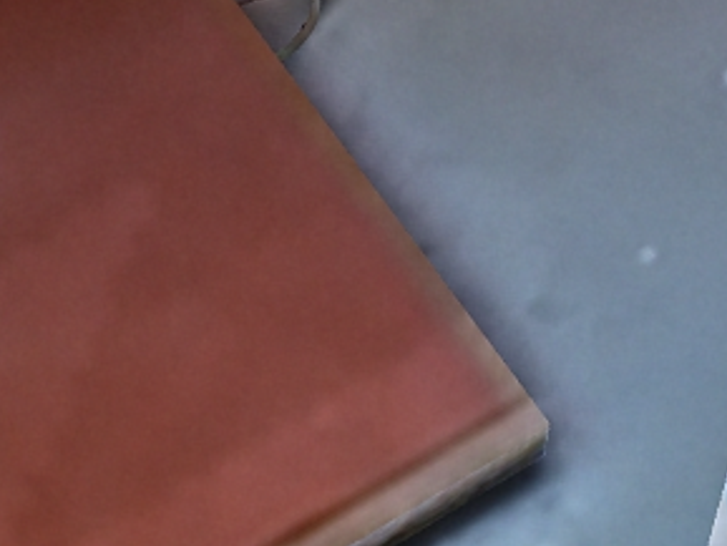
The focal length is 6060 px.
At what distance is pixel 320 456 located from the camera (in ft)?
4.386

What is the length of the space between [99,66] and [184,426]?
9.2cm

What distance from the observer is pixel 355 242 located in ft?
4.464

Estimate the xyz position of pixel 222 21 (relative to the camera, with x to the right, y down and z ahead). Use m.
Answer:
(-0.032, -0.057, 1.383)

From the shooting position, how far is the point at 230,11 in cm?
138.4

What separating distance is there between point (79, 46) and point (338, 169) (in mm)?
66

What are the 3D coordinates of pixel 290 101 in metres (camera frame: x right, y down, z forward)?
(-0.017, -0.039, 1.375)

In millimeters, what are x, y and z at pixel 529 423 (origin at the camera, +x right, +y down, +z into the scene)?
(37, 33, 1344)

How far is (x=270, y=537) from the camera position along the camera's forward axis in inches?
52.26

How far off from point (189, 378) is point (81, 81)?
78 mm

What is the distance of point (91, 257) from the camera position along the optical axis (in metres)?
1.354

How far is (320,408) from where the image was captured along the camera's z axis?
1.342 meters

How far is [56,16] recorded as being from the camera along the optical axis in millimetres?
1381

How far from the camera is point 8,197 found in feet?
4.461

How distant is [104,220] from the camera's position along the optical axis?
135.9 cm
